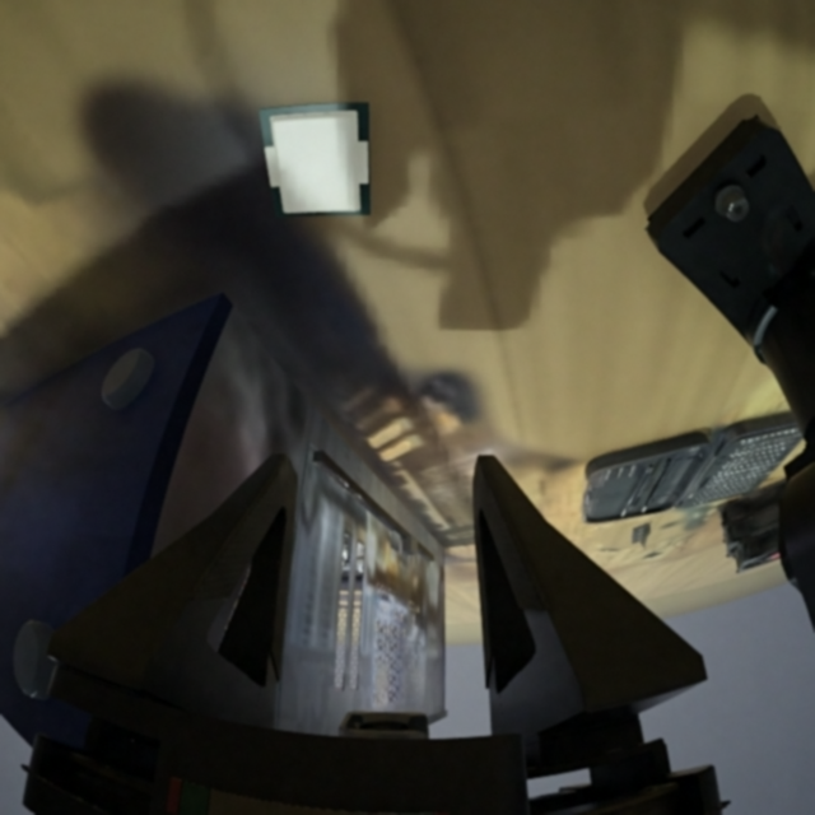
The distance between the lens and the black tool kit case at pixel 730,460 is 281 millimetres.
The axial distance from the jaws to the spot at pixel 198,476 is 19 millimetres.
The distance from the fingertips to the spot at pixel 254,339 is 123 millimetres.
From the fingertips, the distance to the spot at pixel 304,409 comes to 138 millimetres.
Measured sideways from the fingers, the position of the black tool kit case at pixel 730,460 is 281 millimetres right.
